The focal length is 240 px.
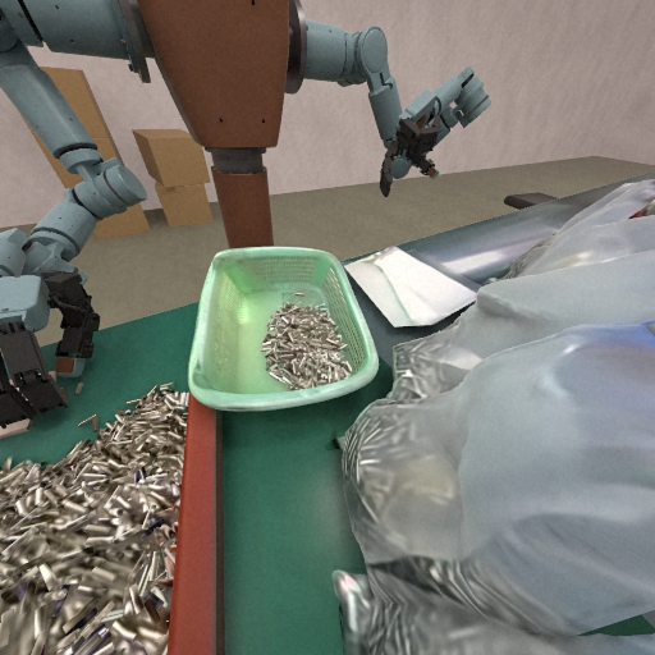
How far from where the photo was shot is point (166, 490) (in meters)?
0.24

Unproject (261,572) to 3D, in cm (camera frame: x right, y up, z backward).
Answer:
(-5.6, -20.8, -20.8)

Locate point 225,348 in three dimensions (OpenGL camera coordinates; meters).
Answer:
(-0.140, -0.029, -0.337)

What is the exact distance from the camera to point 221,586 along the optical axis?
0.20m

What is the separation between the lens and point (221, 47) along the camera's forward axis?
19.26 inches

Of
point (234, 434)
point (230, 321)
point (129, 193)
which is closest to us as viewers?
point (234, 434)

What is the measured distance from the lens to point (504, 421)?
0.435ft

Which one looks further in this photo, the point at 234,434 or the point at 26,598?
the point at 234,434

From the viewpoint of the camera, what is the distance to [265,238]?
81.4 cm

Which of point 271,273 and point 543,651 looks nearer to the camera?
point 543,651

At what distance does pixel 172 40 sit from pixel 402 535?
0.82 metres

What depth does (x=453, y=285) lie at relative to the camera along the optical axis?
495mm

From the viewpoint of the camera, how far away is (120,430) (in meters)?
0.27

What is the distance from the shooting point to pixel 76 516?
0.20m

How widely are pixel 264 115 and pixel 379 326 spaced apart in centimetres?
59.0

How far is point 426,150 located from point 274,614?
80.4 cm

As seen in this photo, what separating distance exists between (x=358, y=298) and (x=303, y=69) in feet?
1.94
